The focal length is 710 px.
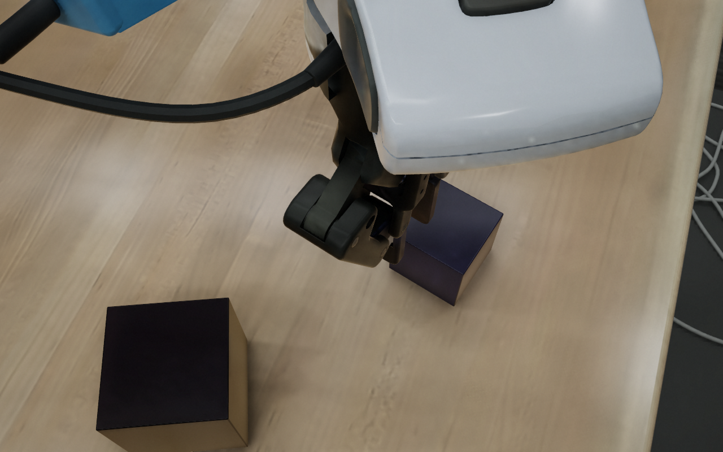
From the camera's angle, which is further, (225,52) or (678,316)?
(678,316)

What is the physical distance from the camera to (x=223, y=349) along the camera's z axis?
372 mm

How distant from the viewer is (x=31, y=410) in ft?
1.40

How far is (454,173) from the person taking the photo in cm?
50.3

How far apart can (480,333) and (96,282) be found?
0.821ft

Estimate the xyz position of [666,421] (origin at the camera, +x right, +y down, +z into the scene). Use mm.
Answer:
(604, 388, 1410)

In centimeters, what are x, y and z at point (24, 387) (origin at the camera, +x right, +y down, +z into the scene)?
(-20.5, 9.8, 43.2)

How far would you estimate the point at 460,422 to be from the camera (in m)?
0.42

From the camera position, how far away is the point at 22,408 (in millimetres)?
426

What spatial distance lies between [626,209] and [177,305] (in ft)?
1.00

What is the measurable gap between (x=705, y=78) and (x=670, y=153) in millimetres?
79

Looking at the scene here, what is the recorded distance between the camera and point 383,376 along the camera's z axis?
1.425 feet

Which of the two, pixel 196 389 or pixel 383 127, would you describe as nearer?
pixel 383 127

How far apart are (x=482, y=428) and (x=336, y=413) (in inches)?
3.40

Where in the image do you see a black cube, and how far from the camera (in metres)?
(201, 353), 0.371 metres

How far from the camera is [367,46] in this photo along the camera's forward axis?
15.3 cm

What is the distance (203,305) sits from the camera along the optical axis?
384 millimetres
